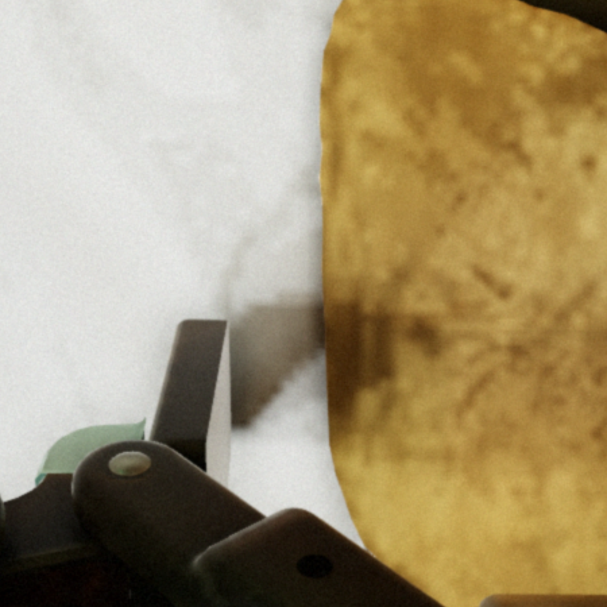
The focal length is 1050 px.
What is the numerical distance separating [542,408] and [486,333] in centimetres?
1.4

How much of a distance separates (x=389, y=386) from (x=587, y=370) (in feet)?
0.095

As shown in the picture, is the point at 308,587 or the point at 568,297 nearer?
the point at 308,587

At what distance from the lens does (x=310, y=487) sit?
164 millimetres

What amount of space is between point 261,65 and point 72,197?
34 millimetres

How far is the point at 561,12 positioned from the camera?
15.2 cm

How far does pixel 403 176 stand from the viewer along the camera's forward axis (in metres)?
0.149

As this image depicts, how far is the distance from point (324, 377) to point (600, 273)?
0.044 m

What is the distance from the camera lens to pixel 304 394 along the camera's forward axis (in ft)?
0.530

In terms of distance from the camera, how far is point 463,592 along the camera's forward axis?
6.34 inches

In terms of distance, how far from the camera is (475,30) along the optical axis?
0.477 feet

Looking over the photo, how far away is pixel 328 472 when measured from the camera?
0.536ft

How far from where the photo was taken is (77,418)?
162 mm

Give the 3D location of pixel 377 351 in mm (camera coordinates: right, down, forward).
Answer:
(11, 7, 154)

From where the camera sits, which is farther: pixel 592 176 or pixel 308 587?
pixel 592 176

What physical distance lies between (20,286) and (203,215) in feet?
0.096

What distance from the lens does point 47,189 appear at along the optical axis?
0.156m

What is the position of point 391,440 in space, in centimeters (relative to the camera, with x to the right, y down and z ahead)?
(1.3, 2.0, 15.6)

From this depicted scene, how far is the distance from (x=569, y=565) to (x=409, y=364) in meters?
0.039

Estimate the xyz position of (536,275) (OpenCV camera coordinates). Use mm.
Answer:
(34, -4, 151)
